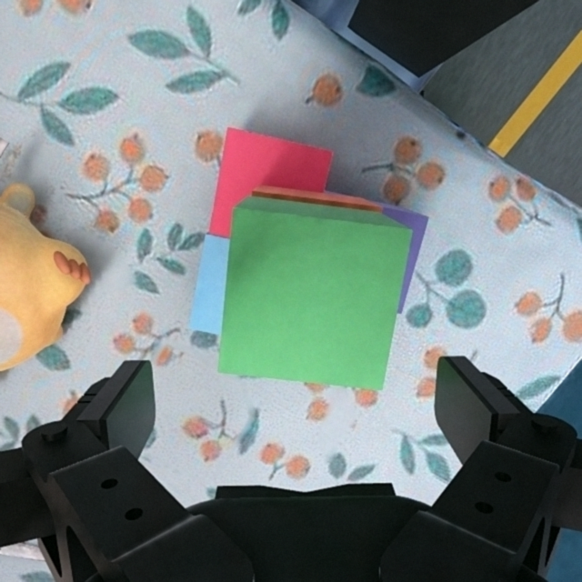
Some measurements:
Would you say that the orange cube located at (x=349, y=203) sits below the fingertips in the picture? No.
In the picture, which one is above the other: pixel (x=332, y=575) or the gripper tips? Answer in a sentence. In the picture, the gripper tips are above pixel (x=332, y=575).
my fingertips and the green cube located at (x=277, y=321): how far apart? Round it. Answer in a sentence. Measured at the fingertips, my distance to the green cube located at (x=277, y=321) is 5 cm.
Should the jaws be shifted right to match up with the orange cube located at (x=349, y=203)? yes
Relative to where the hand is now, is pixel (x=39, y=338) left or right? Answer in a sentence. In the photo, pixel (x=39, y=338) is found to the left of the gripper.
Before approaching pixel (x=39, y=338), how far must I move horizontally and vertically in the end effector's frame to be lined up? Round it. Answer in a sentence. The in-plane displacement from the gripper axis to pixel (x=39, y=338) amounts to 18 cm left and 6 cm down.
